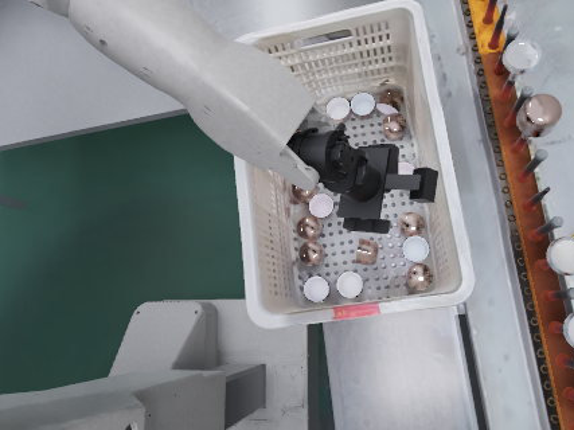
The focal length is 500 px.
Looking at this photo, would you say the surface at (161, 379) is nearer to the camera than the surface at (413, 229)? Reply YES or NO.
YES.

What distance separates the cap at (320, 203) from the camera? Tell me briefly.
Around 112.7 centimetres.

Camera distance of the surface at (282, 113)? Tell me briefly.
Approximately 56.2 centimetres.

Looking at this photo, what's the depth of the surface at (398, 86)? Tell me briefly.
The surface at (398, 86) sits about 111.7 centimetres away.

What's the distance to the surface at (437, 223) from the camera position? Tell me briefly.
89.4 centimetres or so.

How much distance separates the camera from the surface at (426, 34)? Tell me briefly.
Estimated at 83.9 centimetres.

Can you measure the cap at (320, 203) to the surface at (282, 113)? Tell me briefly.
~57.7 centimetres

